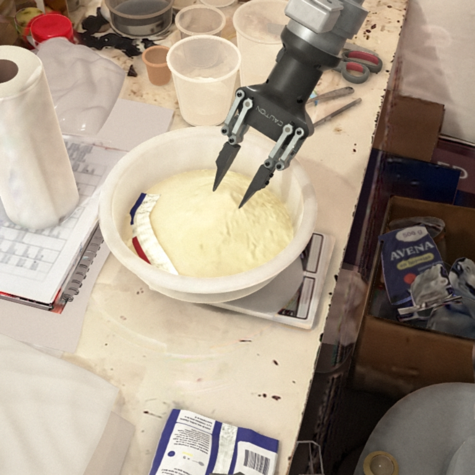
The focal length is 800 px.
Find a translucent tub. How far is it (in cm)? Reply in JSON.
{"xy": [200, 75], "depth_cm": 125.4}
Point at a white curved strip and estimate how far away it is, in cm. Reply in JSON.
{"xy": [145, 233], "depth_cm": 98.6}
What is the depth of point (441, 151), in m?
1.767
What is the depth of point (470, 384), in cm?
155.5
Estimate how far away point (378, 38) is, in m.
1.391
